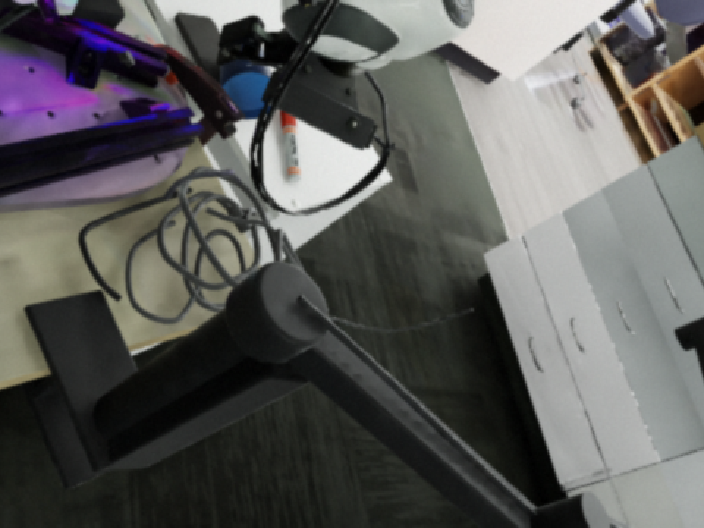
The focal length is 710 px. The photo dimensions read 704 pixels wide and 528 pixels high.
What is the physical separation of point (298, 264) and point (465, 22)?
0.893 feet

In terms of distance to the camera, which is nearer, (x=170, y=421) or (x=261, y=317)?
(x=261, y=317)

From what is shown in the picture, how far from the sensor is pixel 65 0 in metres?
0.530

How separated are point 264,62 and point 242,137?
0.123 meters

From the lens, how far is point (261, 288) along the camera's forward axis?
343mm

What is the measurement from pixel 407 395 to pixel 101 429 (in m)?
0.199

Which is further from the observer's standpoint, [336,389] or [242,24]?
[242,24]

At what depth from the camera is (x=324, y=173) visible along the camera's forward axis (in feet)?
3.315

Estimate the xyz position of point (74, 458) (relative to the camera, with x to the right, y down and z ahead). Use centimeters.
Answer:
(-18.5, 12.9, 46.6)

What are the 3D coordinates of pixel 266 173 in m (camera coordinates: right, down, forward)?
(-0.112, -0.117, 0.915)

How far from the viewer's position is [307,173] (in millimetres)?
980

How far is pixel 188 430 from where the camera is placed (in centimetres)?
40.9

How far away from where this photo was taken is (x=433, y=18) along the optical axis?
63.4 centimetres

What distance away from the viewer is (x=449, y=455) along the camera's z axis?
15.47 inches

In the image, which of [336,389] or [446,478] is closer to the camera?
[336,389]

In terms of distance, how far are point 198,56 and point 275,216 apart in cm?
23.1

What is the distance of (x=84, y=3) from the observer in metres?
0.557
